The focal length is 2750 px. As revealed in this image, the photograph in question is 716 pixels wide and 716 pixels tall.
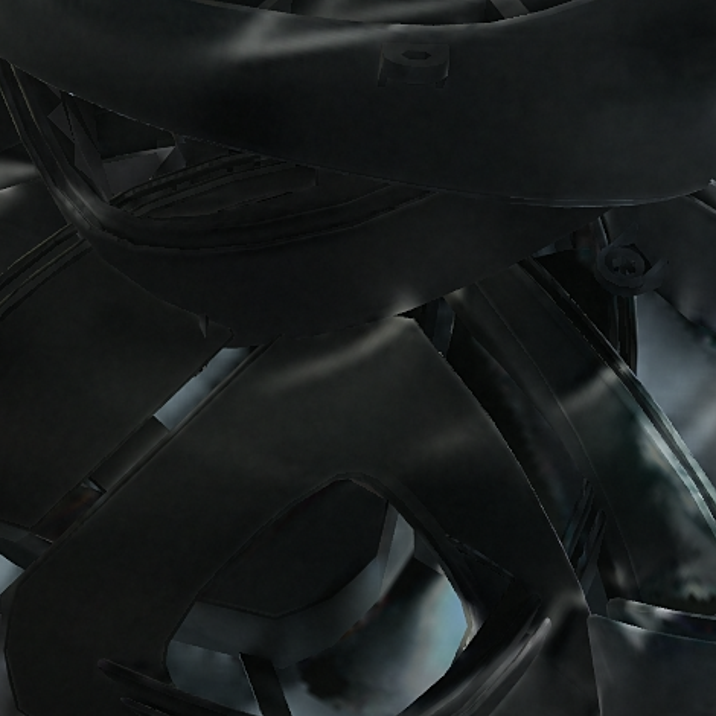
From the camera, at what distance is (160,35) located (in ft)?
1.227

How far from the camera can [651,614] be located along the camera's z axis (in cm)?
36.4

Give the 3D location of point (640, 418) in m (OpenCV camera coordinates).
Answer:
(0.043, 0.009, 0.420)

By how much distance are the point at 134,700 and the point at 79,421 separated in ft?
0.141

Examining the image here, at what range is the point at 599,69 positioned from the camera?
15.14 inches

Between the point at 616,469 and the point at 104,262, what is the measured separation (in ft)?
0.283

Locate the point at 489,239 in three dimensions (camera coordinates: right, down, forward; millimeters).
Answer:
(20, -18, 414)

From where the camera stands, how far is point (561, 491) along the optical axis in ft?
1.444

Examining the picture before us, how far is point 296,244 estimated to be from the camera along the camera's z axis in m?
0.408

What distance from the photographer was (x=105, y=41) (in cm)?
37.9

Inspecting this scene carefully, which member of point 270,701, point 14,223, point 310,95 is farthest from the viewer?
point 14,223

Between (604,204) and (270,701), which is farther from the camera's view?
(270,701)

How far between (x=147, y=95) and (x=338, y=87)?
2.8cm

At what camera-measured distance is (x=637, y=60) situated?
392 mm

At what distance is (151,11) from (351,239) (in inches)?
2.10

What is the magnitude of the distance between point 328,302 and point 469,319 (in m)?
0.037

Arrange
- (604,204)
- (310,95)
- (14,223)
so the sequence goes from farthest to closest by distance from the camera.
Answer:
(14,223)
(604,204)
(310,95)

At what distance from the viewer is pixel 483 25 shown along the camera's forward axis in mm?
367

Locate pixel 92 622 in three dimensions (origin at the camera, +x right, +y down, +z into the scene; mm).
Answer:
(-40, 40, 415)

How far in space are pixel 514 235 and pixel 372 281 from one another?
0.074 ft

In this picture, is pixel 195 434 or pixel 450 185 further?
pixel 195 434

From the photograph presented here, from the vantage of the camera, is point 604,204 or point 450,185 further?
point 604,204

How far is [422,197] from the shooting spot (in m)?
0.406
